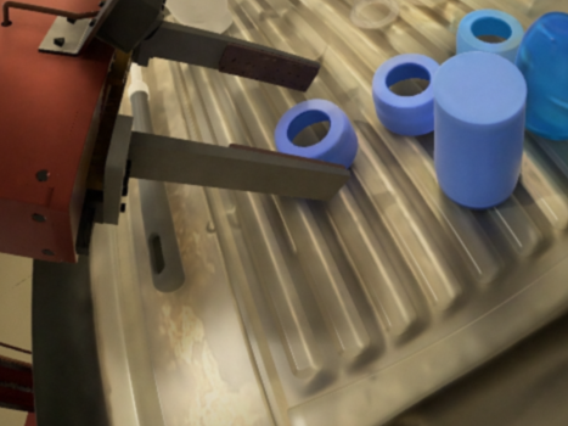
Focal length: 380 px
- the clear nipple located at [378, 11] distance from lens (cm): 23.6
- nearer to lens (the tall blue cap located at [477, 121] / the blue ring collar located at [344, 139]): tall blue cap
- distance to the bottle brush located at [159, 218] minus distance to the blue translucent dome cap located at [551, 57] (cm): 8.8
- est. distance the blue translucent dome cap located at [551, 57] to the bottle brush located at [159, 218] (cm): 22.1
- farther one between pixel [211, 222] and pixel [159, 380]: pixel [211, 222]
